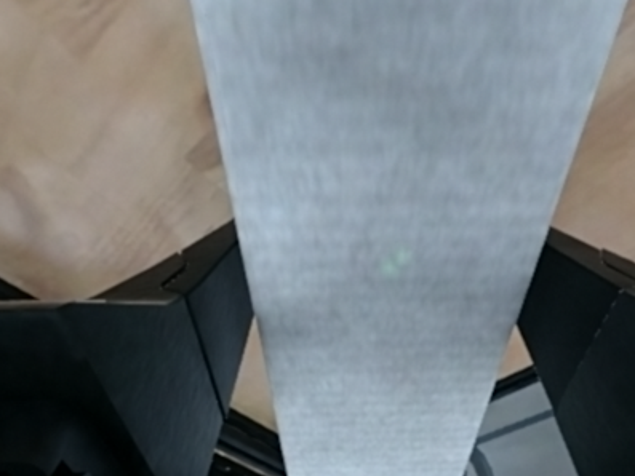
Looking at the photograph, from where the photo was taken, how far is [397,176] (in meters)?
0.062

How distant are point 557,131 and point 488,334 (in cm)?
5.0

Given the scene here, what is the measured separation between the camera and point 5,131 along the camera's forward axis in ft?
0.519

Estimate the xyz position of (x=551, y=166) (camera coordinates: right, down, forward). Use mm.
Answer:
(42, -13, 59)

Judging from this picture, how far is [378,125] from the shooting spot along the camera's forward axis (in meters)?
0.058

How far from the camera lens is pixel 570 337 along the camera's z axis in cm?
6.9

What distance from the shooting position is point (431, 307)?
0.261 feet

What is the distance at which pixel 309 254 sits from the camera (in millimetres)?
73

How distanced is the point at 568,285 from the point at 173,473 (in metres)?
0.082

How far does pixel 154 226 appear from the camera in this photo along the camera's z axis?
0.587ft

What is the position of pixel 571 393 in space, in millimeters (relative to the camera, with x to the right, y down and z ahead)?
(54, 32, 70)

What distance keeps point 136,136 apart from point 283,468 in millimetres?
243

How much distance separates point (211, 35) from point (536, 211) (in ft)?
0.207

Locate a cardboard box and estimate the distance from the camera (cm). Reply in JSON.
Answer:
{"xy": [347, 150], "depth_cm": 6.1}

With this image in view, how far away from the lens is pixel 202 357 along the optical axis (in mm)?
72
